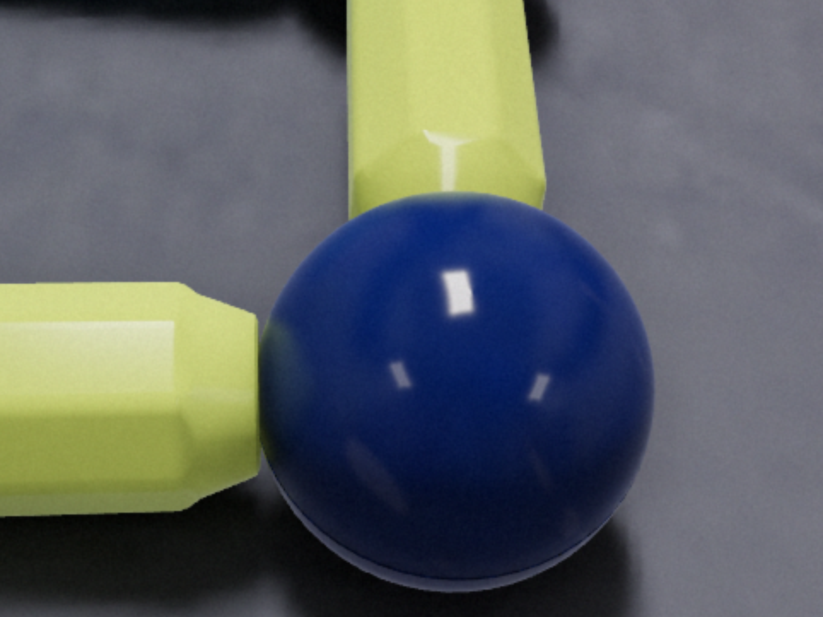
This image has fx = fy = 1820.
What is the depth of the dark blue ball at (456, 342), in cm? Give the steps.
Physical size ≈ 3.3 cm
Edge pixels: (456, 191), (456, 590)
Size in pixels = 590 − 191 = 399 px
Depth = focal length × physical size / size in pixels = 1820 × 3.3 / 399 = 15.1 cm
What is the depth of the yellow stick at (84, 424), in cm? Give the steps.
Physical size ≈ 1.9 cm
Edge pixels: (83, 283), (85, 514)
Size in pixels = √((85 − 83)² + (514 − 283)²) = 231 px
Depth = focal length × physical size / size in pixels = 1820 × 1.9 / 231 = 15.0 cm
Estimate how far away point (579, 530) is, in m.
0.15
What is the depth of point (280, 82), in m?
0.21
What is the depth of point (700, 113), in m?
0.22
